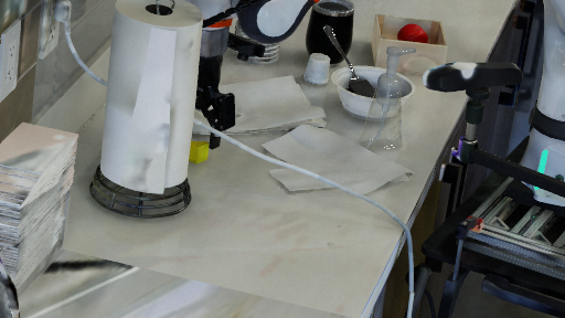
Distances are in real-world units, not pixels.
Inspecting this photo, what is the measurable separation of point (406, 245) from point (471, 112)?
48.1cm

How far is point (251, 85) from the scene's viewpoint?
3930 mm

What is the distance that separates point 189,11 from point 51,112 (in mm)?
319

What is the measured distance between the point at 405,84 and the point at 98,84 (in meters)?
0.58

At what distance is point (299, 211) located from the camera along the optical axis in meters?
3.53

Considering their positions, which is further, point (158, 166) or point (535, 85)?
point (535, 85)

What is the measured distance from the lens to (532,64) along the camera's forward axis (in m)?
5.36

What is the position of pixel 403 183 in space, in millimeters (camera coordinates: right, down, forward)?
(207, 42, 3676)

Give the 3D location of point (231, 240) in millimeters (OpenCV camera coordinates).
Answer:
(-81, 129, 3406)

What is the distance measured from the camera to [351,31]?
409.1 cm

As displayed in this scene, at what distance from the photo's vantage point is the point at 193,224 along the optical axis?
11.281 feet

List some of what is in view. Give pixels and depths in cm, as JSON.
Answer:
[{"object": "white bowl", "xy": [342, 78], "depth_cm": 395.1}, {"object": "white paper towel roll", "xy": [135, 152], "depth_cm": 338.7}, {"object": "white paper sheet", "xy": [295, 144], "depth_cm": 376.0}, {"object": "clear soap dispenser", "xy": [386, 110], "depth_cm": 375.6}, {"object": "black wire stand", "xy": [187, 188], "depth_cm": 352.6}]

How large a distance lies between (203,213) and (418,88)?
29.04 inches

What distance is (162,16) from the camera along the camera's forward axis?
3.34 meters

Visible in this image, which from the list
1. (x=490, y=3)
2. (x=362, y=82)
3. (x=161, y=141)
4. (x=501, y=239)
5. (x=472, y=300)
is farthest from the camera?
(x=472, y=300)

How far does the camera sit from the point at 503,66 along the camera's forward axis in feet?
10.88

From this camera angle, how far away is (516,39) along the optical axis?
16.387ft

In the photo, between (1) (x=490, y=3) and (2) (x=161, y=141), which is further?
(1) (x=490, y=3)
